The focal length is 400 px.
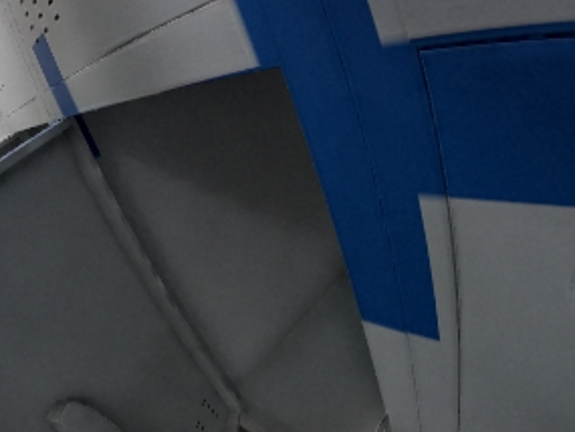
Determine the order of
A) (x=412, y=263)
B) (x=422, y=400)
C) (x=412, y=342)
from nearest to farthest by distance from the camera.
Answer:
1. (x=412, y=263)
2. (x=412, y=342)
3. (x=422, y=400)

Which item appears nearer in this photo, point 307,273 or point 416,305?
point 416,305

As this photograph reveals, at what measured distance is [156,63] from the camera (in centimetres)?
17.5

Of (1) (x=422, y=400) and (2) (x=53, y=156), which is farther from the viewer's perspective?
(2) (x=53, y=156)

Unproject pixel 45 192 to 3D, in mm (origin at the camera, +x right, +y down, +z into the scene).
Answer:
(-204, -16, 299)

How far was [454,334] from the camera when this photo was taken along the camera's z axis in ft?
0.502

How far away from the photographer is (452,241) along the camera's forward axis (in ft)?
0.426

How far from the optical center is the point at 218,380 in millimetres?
505

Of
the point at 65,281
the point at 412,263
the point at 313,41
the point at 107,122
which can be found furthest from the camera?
the point at 107,122

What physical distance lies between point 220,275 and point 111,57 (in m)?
0.379

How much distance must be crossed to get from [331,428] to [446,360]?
0.381 m

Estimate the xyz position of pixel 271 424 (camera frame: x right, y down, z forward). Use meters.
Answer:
(-0.016, 0.290, 0.510)

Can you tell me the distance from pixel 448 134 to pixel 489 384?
0.120 m

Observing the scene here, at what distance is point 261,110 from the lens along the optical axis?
0.551 m

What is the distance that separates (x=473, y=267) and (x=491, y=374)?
0.062 m

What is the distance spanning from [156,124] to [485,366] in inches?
16.04

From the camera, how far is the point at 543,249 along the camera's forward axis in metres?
0.106

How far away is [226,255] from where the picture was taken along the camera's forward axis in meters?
0.541

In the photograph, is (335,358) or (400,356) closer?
(400,356)

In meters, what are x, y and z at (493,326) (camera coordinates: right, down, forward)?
(0.078, 0.043, 0.137)

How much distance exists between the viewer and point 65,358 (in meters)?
0.279

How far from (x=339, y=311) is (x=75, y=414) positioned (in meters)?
0.480

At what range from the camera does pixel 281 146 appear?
1.933 ft
